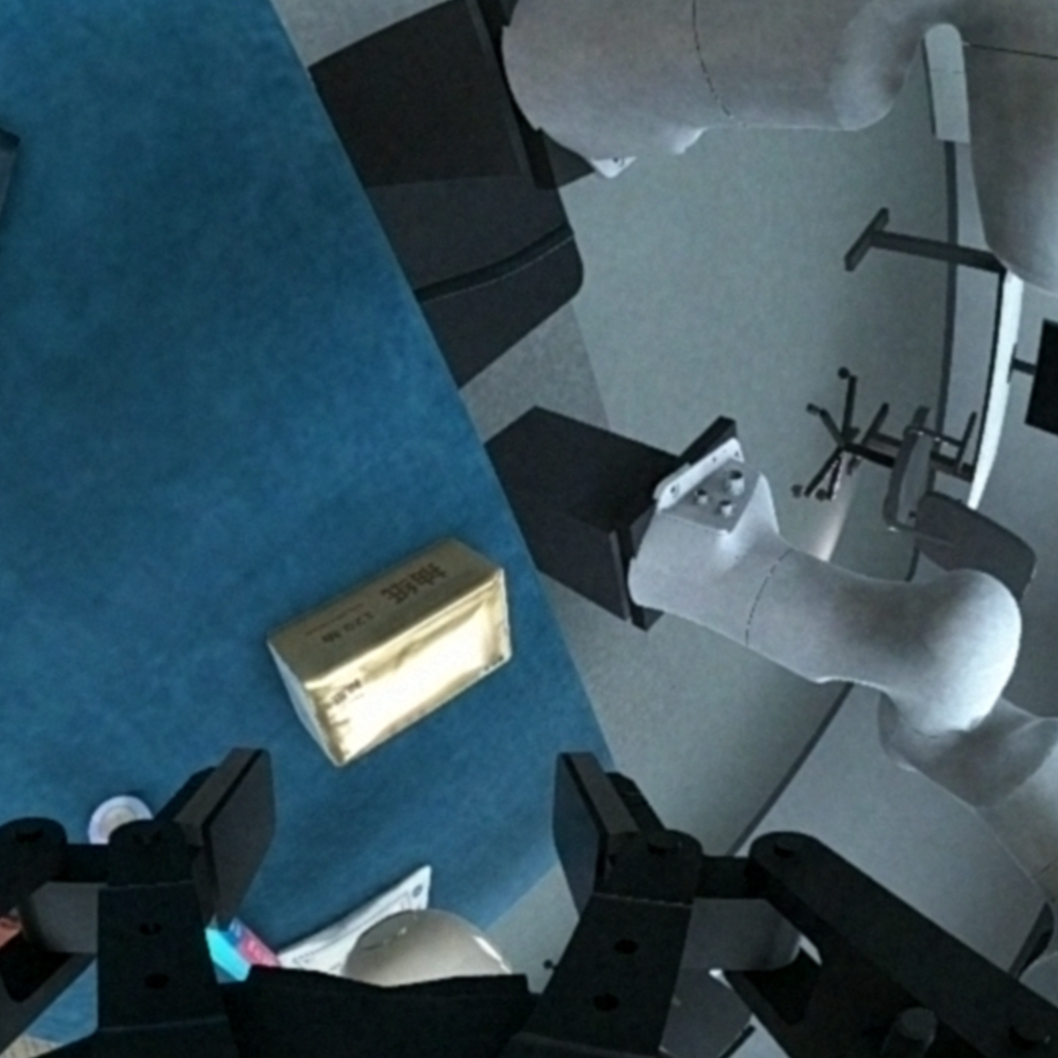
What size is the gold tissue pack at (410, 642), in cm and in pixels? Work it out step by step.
True size ≈ 16.7 cm
Opposite edges: (293, 705), (505, 591)
Size in pixels = √((505 - 293)² + (705 - 591)²) = 241 px
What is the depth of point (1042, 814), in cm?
29.0
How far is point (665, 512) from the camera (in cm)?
62.4
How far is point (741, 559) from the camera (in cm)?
57.1
